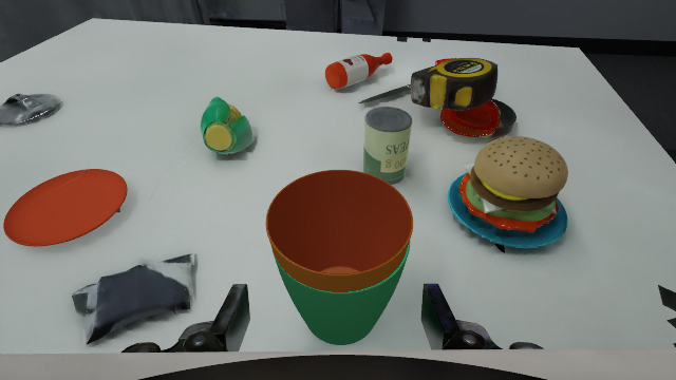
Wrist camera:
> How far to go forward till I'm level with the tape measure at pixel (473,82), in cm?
About 23.3 cm.
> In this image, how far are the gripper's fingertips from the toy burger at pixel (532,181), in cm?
About 17.4 cm.
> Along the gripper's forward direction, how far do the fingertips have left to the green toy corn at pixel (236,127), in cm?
About 21.4 cm.
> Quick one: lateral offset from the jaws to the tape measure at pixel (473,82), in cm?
14.3 cm to the right.
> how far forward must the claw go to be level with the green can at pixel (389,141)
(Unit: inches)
About 6.1 in.
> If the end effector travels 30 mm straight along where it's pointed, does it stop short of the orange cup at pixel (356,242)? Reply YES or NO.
YES.
